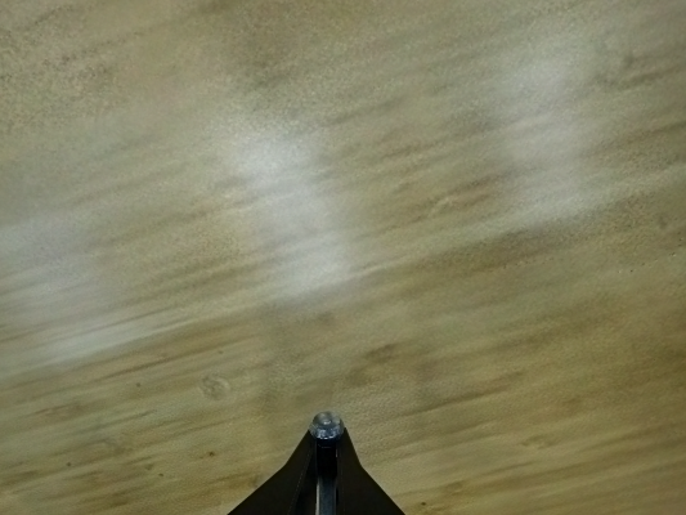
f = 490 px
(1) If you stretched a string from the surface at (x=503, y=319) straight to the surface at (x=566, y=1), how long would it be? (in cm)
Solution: 12.4 cm
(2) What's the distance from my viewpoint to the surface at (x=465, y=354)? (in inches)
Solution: 8.6 in
